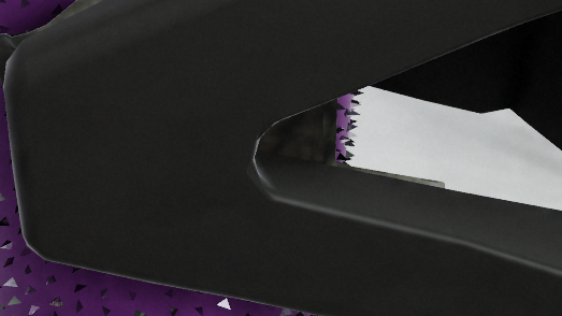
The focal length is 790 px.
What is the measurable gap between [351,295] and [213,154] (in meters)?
0.016

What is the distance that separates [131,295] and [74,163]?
20 mm

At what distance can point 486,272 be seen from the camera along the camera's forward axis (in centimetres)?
5.8

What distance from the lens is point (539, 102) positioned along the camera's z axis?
4.70 inches

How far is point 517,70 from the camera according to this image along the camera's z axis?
0.403 ft

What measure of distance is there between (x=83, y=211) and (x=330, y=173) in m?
0.018

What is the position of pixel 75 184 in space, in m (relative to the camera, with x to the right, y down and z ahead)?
(-0.013, 0.002, 0.048)

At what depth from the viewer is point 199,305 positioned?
0.067 metres

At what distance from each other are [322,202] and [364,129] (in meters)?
0.545

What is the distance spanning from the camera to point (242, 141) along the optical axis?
0.048 metres

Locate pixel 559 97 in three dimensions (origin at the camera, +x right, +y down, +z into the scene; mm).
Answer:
(40, -9, 115)

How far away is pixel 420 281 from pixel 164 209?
0.78 inches

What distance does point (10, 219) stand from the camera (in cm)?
6.4

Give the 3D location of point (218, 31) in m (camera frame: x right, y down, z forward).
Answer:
(-0.004, -0.007, 0.044)

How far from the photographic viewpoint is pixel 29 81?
0.145ft

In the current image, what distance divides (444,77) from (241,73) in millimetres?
77

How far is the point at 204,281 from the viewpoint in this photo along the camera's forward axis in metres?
0.054

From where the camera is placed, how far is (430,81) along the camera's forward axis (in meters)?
0.117
